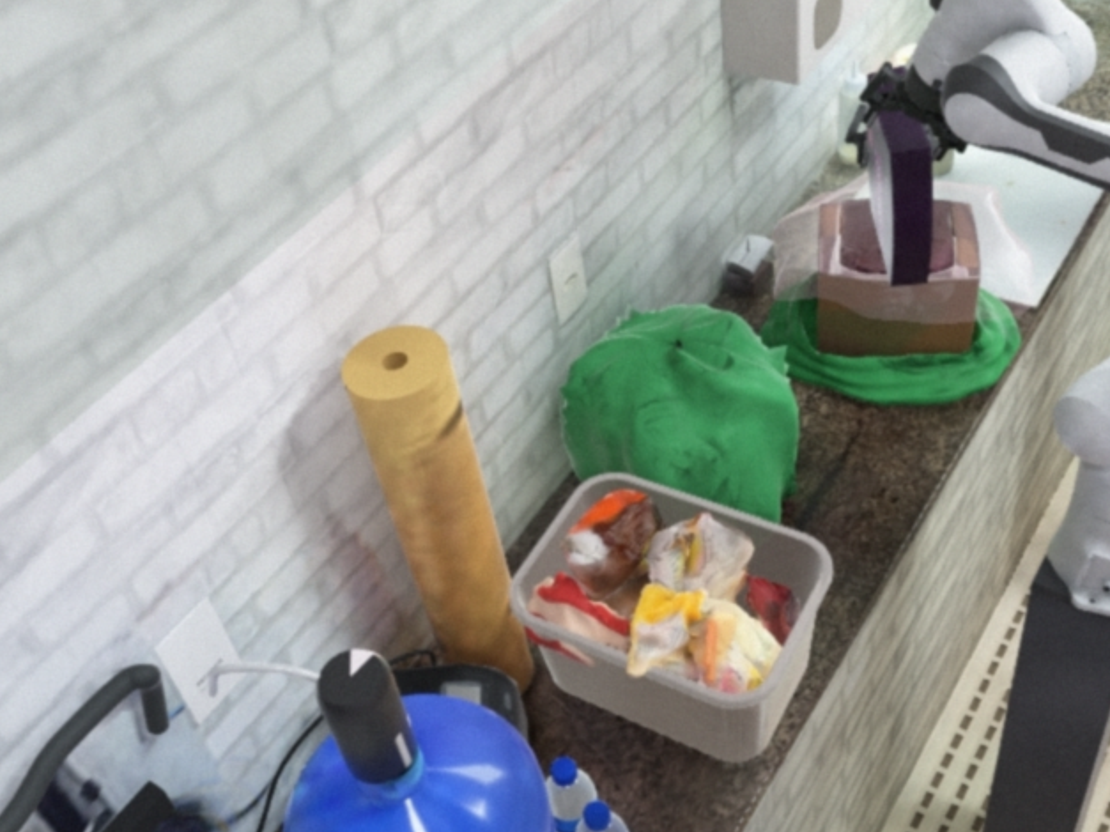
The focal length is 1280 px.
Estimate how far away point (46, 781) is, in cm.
124.9
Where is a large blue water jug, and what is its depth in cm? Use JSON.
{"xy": [439, 754], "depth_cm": 125.2}
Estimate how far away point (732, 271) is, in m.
2.300
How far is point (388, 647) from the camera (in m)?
1.780
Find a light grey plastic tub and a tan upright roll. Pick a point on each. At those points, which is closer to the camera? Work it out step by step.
Light grey plastic tub: at (778, 558), depth ≈ 169.5 cm
Tan upright roll: at (443, 498), depth ≈ 148.6 cm
Comparison: 148.6 < 169.5
Closer: tan upright roll
